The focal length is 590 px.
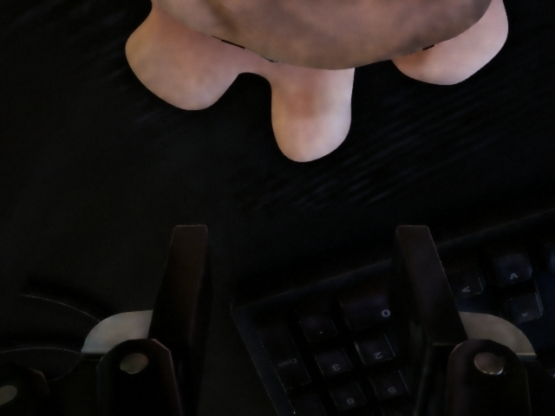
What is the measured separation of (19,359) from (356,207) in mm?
193

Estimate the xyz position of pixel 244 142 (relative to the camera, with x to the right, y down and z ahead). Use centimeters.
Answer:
(-1.4, -2.8, 25.1)

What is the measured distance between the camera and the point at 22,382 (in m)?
0.089

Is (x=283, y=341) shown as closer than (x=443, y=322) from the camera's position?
No

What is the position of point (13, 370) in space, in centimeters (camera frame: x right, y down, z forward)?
(-4.1, 2.5, 9.1)

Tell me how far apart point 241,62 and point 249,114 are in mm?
37

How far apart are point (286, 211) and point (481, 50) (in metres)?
0.104

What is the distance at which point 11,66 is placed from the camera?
0.795 ft

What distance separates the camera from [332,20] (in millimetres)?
144

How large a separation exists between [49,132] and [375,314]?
0.159 meters

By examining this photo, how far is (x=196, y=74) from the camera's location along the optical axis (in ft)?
0.702

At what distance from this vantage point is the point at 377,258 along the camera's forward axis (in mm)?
251

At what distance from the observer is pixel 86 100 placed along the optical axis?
247 mm

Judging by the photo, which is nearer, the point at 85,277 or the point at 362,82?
the point at 362,82

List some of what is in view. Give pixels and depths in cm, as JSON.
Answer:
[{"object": "dark cable", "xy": [97, 315], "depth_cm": 28.7}]

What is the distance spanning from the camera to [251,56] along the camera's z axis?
0.211 meters

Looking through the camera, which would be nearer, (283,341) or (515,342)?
(515,342)

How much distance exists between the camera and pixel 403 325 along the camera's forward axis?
123 mm
